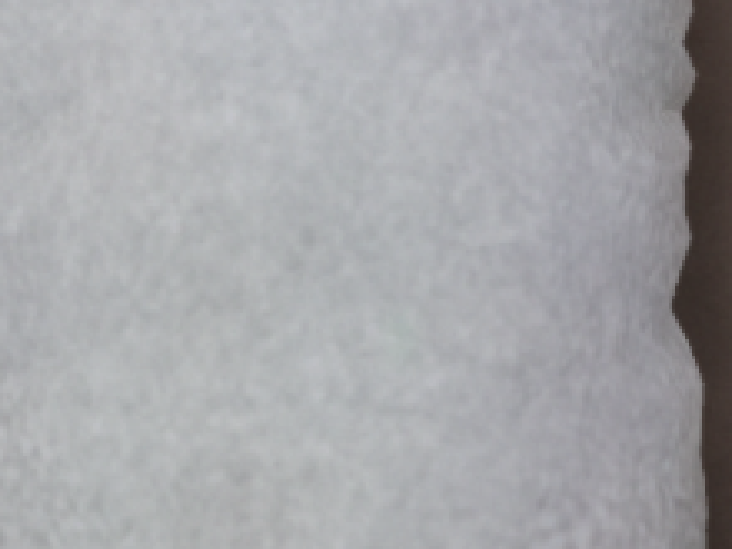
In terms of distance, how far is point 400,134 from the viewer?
124mm

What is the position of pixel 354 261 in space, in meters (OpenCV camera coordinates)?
(-0.001, -0.001, 0.123)

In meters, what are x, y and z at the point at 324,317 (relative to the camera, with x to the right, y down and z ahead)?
(-0.003, 0.003, 0.123)

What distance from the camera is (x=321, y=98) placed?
124 mm

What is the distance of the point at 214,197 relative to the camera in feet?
0.408

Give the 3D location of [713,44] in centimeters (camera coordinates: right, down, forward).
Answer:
(4.2, -2.8, 19.2)

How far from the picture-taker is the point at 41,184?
0.129m

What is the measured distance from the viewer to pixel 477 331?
4.86 inches

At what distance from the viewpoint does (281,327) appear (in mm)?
123

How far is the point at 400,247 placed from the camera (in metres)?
0.123

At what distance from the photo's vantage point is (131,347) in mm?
126

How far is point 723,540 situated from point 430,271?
82mm

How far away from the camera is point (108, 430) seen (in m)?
0.126
